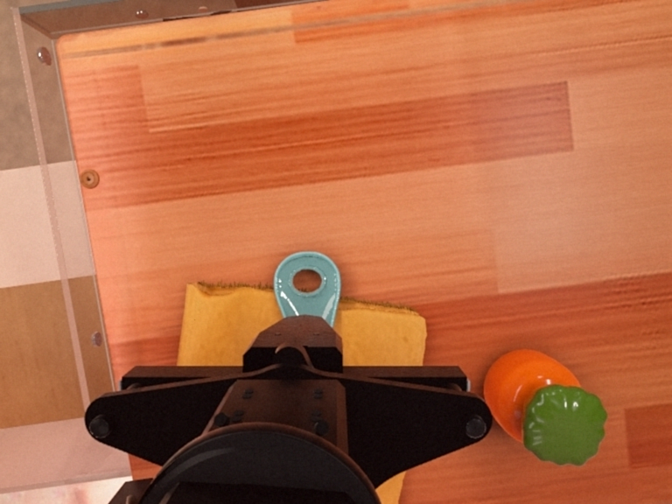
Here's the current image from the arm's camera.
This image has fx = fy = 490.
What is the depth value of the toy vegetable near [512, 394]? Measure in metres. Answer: around 0.205m
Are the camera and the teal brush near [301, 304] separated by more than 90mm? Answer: yes
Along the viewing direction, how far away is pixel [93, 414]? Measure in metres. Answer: around 0.123m
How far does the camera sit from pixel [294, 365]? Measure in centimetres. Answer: around 12.3cm
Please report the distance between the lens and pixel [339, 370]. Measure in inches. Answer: around 5.4in
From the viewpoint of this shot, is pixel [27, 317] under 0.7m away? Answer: yes
